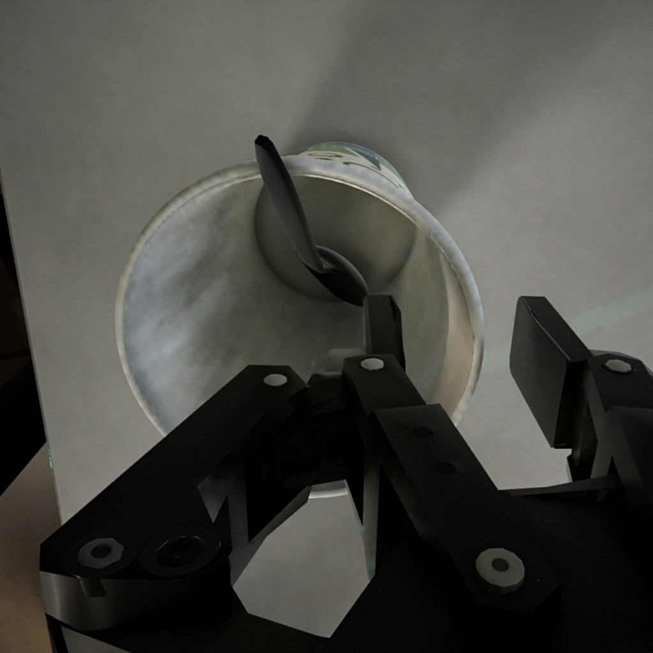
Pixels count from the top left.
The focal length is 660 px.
**Checking: how far is the black plastic spoon located at [293, 220] from my camera right now?**
about 6.1 inches

**Report the depth value at pixel [372, 206].**
about 9.6 inches

**From this vantage point, how far off is pixel [648, 107]?**
about 9.0 inches

**what depth is pixel [359, 190] at**
about 9.5 inches

**How far off is pixel [139, 216] from whoever took this picture?**
about 10.5 inches

**Please estimate how far pixel [2, 180] lies from the black plastic spoon located at [293, 220].**
about 6.7 inches

**Q: distance between pixel [139, 216] and pixel [359, 190]?**
about 3.6 inches

**How far apart are pixel [372, 206] and pixel [555, 329] in real space, point to point?**
about 4.3 inches

